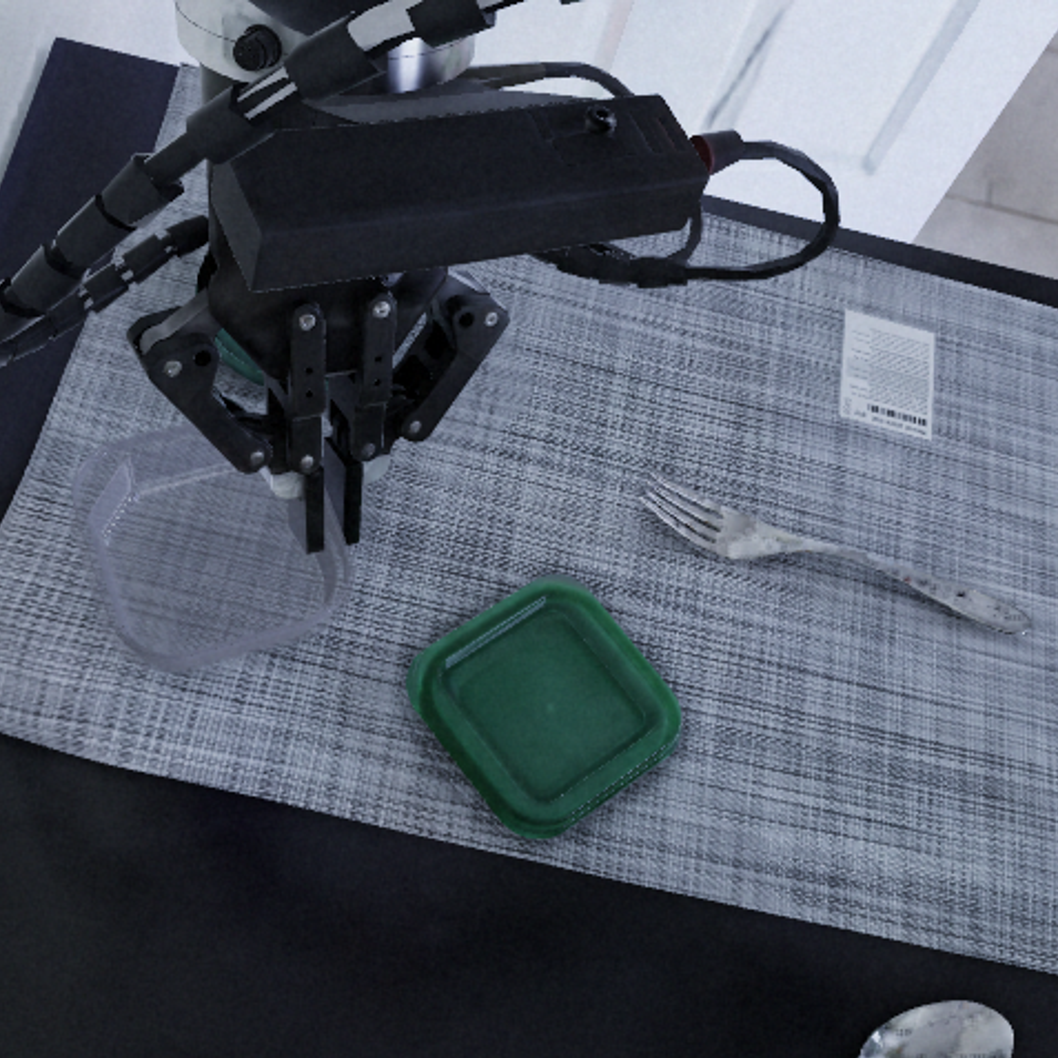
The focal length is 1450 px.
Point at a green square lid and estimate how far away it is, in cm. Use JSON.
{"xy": [506, 677], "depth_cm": 56.4}
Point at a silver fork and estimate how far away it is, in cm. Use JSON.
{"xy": [737, 540], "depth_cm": 61.3}
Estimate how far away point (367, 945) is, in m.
0.515
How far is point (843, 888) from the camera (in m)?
0.557
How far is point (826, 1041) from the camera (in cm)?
53.3
